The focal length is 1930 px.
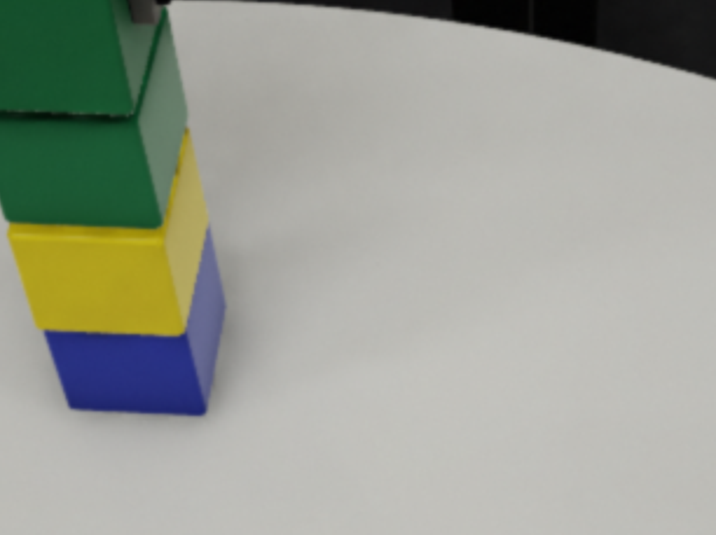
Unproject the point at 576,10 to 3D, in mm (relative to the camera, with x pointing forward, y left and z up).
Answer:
(1198, -136, 160)

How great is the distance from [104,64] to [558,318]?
0.22 m

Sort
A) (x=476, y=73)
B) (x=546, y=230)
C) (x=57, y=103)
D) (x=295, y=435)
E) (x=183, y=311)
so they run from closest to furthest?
(x=57, y=103) < (x=183, y=311) < (x=295, y=435) < (x=546, y=230) < (x=476, y=73)

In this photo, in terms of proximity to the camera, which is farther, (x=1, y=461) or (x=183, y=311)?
(x=1, y=461)

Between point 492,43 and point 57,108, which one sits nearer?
point 57,108

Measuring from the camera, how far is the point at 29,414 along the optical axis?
672mm

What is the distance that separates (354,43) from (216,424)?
18.8cm

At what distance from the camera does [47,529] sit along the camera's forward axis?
643 millimetres

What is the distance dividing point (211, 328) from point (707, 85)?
222mm

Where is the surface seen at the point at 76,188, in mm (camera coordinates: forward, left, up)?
(575, 84, 24)

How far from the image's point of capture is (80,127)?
0.55m

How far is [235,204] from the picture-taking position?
2.383 ft

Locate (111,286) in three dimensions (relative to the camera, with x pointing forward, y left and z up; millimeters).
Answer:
(605, 77, -6)

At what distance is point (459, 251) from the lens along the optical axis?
70.5 cm

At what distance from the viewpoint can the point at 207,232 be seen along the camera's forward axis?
654 mm

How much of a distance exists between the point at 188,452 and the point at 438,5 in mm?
937

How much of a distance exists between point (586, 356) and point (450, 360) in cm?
4.7

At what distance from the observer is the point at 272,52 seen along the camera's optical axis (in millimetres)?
776

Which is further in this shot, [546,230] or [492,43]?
[492,43]

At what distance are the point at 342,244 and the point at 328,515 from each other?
0.12 m

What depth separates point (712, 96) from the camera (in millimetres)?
744

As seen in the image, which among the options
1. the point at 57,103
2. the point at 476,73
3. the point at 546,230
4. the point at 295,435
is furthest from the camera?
the point at 476,73

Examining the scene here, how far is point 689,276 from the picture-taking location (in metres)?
0.69
